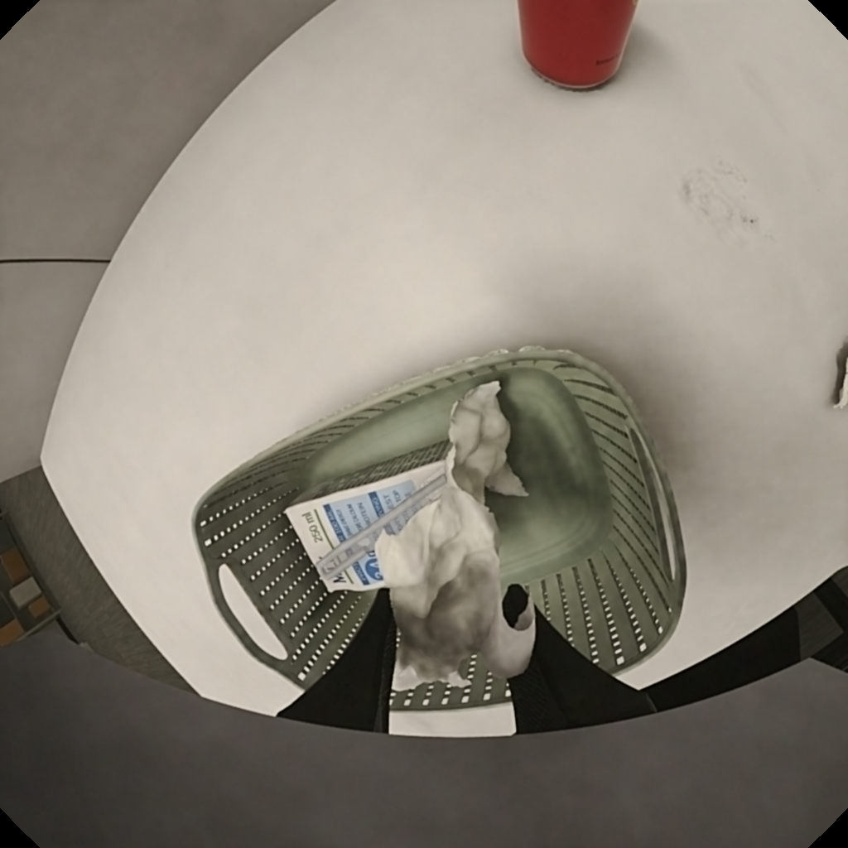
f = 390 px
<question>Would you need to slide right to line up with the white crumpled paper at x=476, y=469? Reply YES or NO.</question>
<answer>YES</answer>
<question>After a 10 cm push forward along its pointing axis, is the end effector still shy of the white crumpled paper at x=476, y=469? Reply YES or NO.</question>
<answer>NO</answer>
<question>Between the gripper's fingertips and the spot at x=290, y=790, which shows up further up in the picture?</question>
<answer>the gripper's fingertips</answer>
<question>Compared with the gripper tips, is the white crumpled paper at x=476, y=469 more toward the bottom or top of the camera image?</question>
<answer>top</answer>
